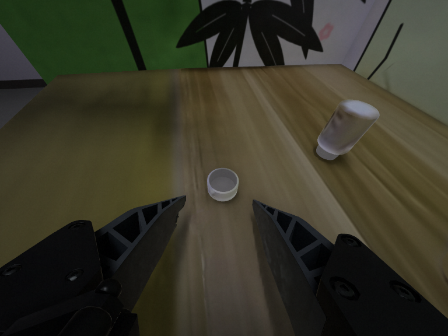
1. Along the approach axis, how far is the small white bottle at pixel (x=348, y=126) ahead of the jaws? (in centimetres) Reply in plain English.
Counting only the direction the gripper points, the small white bottle at pixel (x=348, y=126) is ahead of the jaw tips by 4.0 cm.
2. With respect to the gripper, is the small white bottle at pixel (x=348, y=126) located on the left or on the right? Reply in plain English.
To line up with the small white bottle at pixel (x=348, y=126), the gripper must shift right.
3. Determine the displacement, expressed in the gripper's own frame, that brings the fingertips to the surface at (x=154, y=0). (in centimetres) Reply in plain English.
In the end effector's own frame, reaching the surface at (x=154, y=0) takes a move of 10.7 cm to the left, 23.1 cm up and 19.8 cm forward.
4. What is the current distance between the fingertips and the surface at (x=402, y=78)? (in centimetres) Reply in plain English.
Straight-line range from the fingertips to the surface at (x=402, y=78): 39.0 cm.
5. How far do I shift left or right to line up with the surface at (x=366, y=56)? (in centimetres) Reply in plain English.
Measured sideways from the fingers, the position of the surface at (x=366, y=56) is 28.9 cm to the right.
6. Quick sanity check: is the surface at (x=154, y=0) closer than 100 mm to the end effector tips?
no
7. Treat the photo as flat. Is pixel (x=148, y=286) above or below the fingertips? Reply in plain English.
In the photo, pixel (x=148, y=286) is below the fingertips.
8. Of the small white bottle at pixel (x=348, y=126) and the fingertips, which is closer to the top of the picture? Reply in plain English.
The small white bottle at pixel (x=348, y=126) is nearer the top of the picture than the fingertips.
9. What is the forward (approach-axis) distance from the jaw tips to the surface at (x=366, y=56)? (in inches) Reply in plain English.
In the pointing direction, the distance still to close between the jaws and the surface at (x=366, y=56) is 10.9 in.
